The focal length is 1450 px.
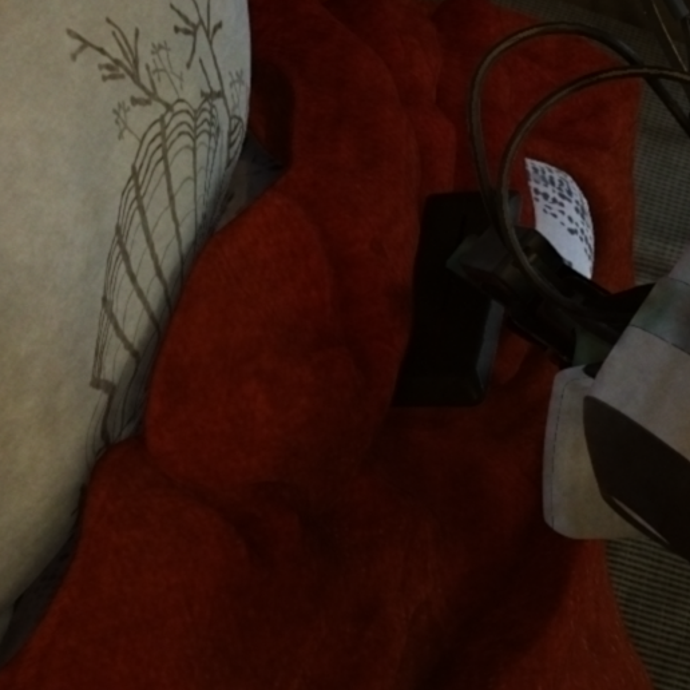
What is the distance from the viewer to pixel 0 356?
53.2cm

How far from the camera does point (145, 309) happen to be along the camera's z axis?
64.8cm

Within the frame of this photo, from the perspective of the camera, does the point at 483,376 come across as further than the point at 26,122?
Yes

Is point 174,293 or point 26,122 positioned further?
point 174,293

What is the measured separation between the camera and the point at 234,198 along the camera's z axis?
90.0 cm

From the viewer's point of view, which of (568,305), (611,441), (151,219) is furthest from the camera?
(151,219)

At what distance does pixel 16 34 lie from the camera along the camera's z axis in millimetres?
562

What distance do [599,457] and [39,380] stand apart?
230 millimetres

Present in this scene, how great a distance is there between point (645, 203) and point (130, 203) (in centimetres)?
65.9

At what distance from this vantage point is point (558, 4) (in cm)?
137.2

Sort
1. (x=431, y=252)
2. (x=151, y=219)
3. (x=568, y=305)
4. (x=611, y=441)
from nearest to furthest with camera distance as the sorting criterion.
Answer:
(x=611, y=441)
(x=568, y=305)
(x=151, y=219)
(x=431, y=252)

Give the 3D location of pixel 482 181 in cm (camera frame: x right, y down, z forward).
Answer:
(5.0, -6.0, 53.2)

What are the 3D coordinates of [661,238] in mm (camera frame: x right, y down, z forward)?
(253, -85, 1153)

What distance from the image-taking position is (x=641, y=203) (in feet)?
3.875

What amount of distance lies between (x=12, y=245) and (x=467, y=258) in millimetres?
222

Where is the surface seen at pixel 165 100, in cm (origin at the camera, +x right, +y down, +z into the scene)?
(-8.0, -10.9, 64.7)

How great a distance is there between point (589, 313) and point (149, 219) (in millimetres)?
209

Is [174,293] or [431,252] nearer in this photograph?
[174,293]

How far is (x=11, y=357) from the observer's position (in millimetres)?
539

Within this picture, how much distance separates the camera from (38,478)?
0.597m

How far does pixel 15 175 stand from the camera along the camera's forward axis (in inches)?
20.77

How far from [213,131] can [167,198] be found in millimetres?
74
